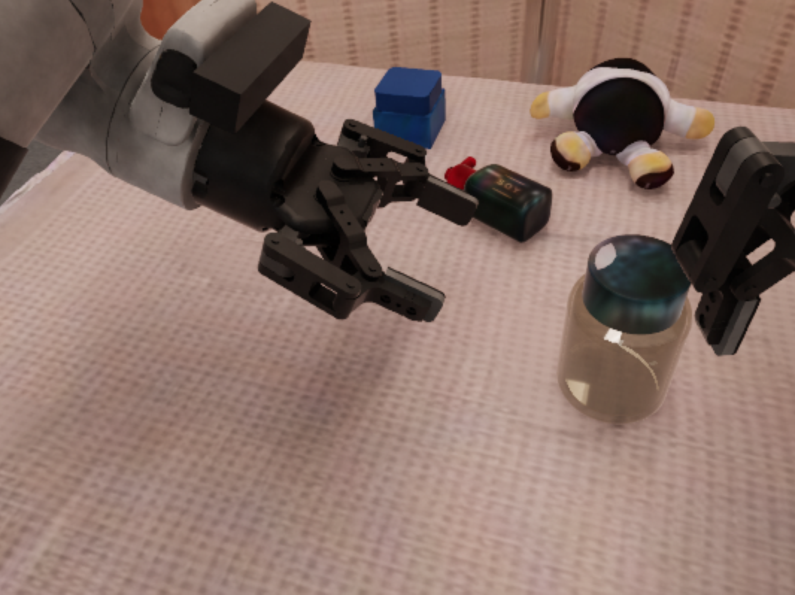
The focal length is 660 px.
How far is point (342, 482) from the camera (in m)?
0.423
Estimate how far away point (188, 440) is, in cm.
45.2
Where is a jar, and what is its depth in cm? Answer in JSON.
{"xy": [631, 366], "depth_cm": 39.4}
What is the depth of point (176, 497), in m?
0.422
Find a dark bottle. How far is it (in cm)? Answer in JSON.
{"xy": [500, 188], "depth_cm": 56.5}
